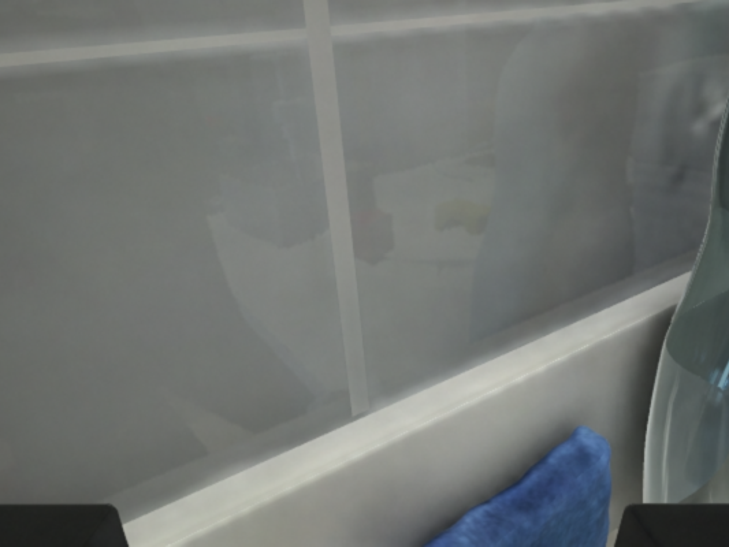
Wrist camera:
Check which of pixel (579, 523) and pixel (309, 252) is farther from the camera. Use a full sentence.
When pixel (579, 523) and pixel (309, 252) are compared by camera distance, the farther is pixel (579, 523).
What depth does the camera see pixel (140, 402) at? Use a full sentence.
Seen from the camera, pixel (140, 402) lies at a depth of 4.9 in.
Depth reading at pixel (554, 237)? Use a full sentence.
Pixel (554, 237) sits 7.1 in from the camera.
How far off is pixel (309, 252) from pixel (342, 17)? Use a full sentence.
Between pixel (342, 17) and pixel (309, 252), the distance is 2.1 in.
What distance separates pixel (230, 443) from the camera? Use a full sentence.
The scene depth at pixel (230, 443) is 5.5 in.
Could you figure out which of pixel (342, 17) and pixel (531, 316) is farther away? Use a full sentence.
For pixel (342, 17) versus pixel (531, 316), the deeper object is pixel (531, 316).
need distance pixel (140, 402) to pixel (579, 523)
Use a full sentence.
Pixel (140, 402) and pixel (579, 523) are 5.5 in apart.
